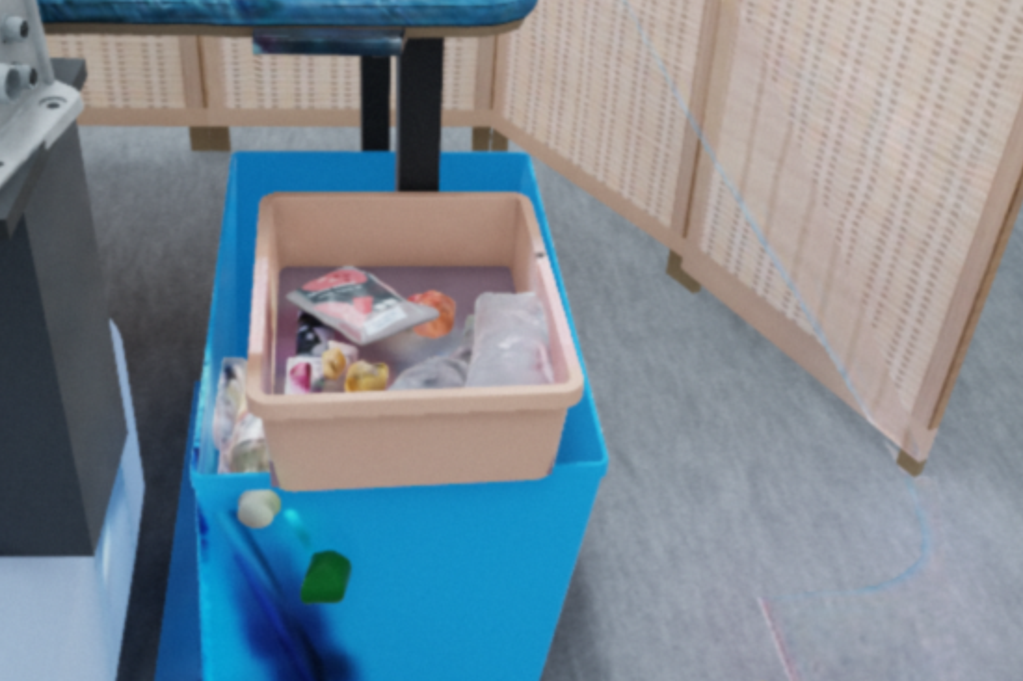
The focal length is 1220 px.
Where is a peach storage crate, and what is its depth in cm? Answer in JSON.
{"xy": [508, 438], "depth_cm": 100.3}
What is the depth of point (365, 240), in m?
1.21
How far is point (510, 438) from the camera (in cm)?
100.3
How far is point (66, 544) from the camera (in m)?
0.91
